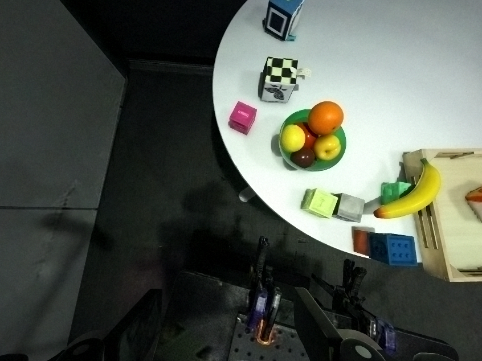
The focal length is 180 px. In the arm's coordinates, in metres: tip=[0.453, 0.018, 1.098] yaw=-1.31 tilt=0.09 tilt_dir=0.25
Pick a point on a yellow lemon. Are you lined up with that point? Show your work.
Yellow lemon: pixel (294, 134)
Going straight down, the gripper lands at: (235, 219)
Gap right in the image ≈ 0.128 m
Gap up in the image ≈ 0.212 m
Image right, in the arm's axes = (cos(yaw), sin(yaw)) = (cos(-1.31), sin(-1.31)) = (0.258, -0.966)
Image up, in the arm's axes = (-sin(yaw), cos(yaw)) = (0.966, 0.258)
Move = gap right · image right + gap up · image up = 0.128 · (0.258, -0.966) + 0.212 · (0.966, 0.258) = (0.238, -0.069) m
New position = tip + move = (0.453, 0.018) + (0.238, -0.069) = (0.691, -0.051) m
Distance to move = √(0.238² + (-0.069)²) = 0.248 m
Lined up (within 0.02 m)? 0.248 ≥ 0.02, so no
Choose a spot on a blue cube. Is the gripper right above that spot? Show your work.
Blue cube: pixel (404, 248)
Going straight down, the gripper lands at: (235, 219)
Gap right in the image ≈ 0.330 m
Gap up in the image ≈ -0.019 m
Image right, in the arm's axes = (cos(yaw), sin(yaw)) = (cos(-1.31), sin(-1.31)) = (0.258, -0.966)
Image up, in the arm's axes = (-sin(yaw), cos(yaw)) = (0.966, 0.258)
Move = gap right · image right + gap up · image up = 0.330 · (0.258, -0.966) + (-0.019) · (0.966, 0.258) = (0.067, -0.324) m
New position = tip + move = (0.453, 0.018) + (0.067, -0.324) = (0.520, -0.306) m
Distance to move = √(0.067² + (-0.324)²) = 0.331 m
Lined up (within 0.02 m)? 0.331 ≥ 0.02, so no
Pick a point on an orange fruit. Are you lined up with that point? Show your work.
Orange fruit: pixel (324, 124)
Going straight down, the gripper lands at: (235, 219)
Gap right in the image ≈ 0.187 m
Gap up in the image ≈ 0.227 m
Image right, in the arm's axes = (cos(yaw), sin(yaw)) = (cos(-1.31), sin(-1.31)) = (0.258, -0.966)
Image up, in the arm's axes = (-sin(yaw), cos(yaw)) = (0.966, 0.258)
Move = gap right · image right + gap up · image up = 0.187 · (0.258, -0.966) + 0.227 · (0.966, 0.258) = (0.268, -0.122) m
New position = tip + move = (0.453, 0.018) + (0.268, -0.122) = (0.721, -0.104) m
Distance to move = √(0.268² + (-0.122)²) = 0.294 m
Lined up (within 0.02 m)? 0.294 ≥ 0.02, so no
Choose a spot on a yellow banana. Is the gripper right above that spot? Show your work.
Yellow banana: pixel (397, 209)
Going straight down, the gripper lands at: (235, 219)
Gap right in the image ≈ 0.350 m
Gap up in the image ≈ 0.056 m
Image right, in the arm's axes = (cos(yaw), sin(yaw)) = (cos(-1.31), sin(-1.31)) = (0.258, -0.966)
Image up, in the arm's axes = (-sin(yaw), cos(yaw)) = (0.966, 0.258)
Move = gap right · image right + gap up · image up = 0.350 · (0.258, -0.966) + 0.056 · (0.966, 0.258) = (0.144, -0.324) m
New position = tip + move = (0.453, 0.018) + (0.144, -0.324) = (0.597, -0.306) m
Distance to move = √(0.144² + (-0.324)²) = 0.355 m
Lined up (within 0.02 m)? 0.355 ≥ 0.02, so no
